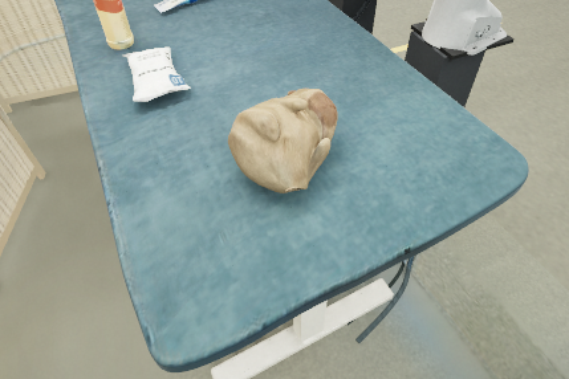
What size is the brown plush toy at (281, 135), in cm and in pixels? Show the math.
Physical size ≈ 19.3 cm
Endpoints: (253, 181), (311, 88)
Size in pixels = √((311 − 253)² + (181 − 88)²) = 110 px
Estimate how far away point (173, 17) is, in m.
1.135
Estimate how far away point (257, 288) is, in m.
0.576
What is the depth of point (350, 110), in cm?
85.9
